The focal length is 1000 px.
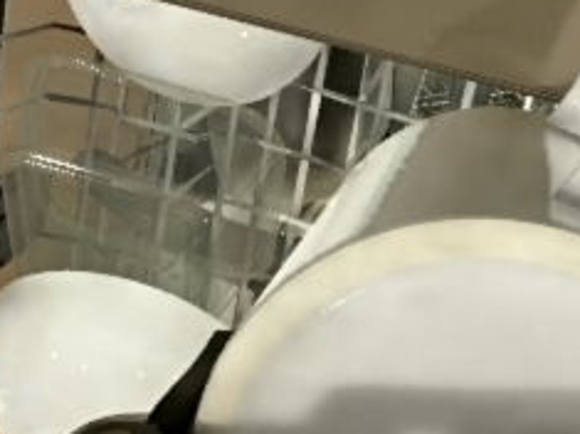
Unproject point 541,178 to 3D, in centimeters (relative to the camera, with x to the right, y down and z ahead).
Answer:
(3.8, -0.6, 14.9)

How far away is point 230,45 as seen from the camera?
19.96 inches

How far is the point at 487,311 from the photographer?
0.130 m

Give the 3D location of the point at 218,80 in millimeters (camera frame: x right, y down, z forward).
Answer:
(-33, -69, 526)

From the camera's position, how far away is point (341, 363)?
0.445 feet

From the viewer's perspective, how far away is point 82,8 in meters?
0.540

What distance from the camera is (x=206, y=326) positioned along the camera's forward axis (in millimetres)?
557

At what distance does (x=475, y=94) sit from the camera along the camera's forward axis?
56.8 centimetres

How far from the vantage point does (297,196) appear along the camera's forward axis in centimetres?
62.2

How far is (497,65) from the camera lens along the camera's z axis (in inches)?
10.40
